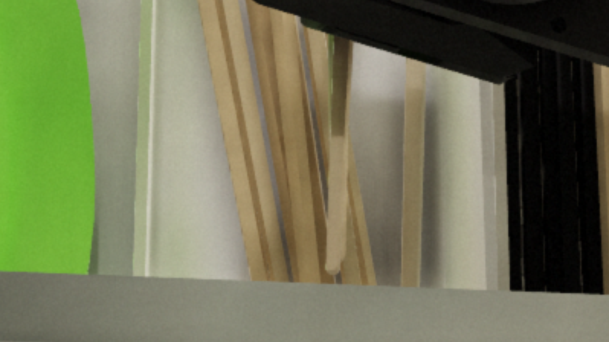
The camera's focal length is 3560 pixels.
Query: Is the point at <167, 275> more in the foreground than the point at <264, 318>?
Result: no
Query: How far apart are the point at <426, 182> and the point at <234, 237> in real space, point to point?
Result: around 57 mm
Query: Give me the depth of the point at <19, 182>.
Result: around 926 mm
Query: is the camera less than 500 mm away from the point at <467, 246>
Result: no
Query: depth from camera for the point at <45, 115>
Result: around 936 mm
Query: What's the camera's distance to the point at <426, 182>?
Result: around 975 mm
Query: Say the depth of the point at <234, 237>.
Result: around 959 mm
